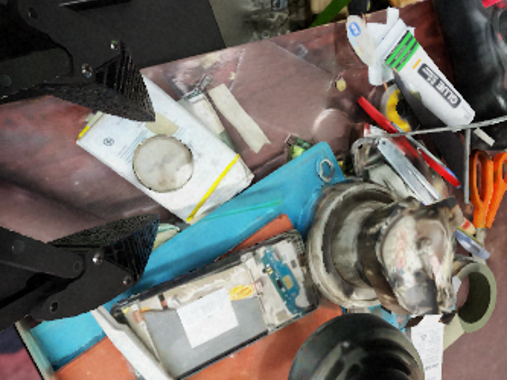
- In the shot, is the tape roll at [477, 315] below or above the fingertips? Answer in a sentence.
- The tape roll at [477, 315] appears below the fingertips in the shot.
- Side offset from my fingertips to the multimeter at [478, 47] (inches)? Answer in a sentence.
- The side offset from the fingertips to the multimeter at [478, 47] works out to 10.4 inches to the right.
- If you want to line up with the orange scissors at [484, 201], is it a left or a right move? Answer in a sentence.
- In the photo, the orange scissors at [484, 201] is found to the right of the gripper.
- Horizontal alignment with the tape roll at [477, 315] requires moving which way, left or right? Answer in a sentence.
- In this image, the tape roll at [477, 315] sits on the gripper's right.
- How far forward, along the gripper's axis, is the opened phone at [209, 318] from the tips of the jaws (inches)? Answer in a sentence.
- The forward distance from the fingertips along the approach axis to the opened phone at [209, 318] is 0.7 inches.
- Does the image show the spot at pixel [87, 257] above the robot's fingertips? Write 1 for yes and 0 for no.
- 0.
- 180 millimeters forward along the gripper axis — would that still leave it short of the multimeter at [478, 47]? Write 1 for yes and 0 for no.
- 0
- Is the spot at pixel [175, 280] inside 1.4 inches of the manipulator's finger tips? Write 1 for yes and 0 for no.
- 0
